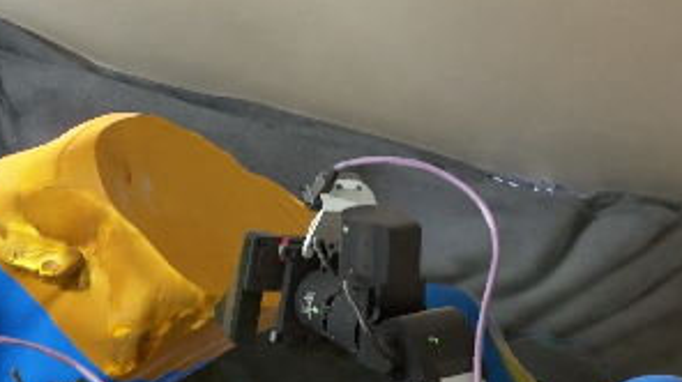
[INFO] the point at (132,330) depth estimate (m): 3.4
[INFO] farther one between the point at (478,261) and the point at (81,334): point at (478,261)
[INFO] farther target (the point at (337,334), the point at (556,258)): point at (556,258)
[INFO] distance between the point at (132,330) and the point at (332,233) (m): 0.3
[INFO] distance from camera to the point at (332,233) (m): 3.2
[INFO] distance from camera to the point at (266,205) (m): 3.6
